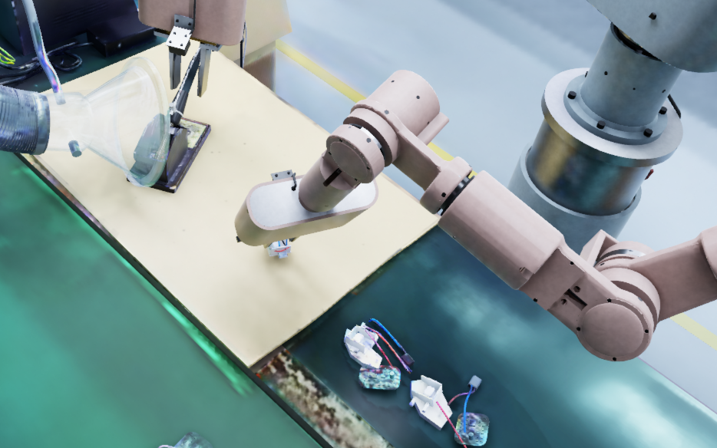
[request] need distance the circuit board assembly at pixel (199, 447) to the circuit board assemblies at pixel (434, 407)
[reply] 278 mm.
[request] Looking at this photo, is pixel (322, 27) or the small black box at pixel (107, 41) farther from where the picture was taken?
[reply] Pixel (322, 27).
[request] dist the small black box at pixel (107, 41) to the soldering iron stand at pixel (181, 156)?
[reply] 299 mm.
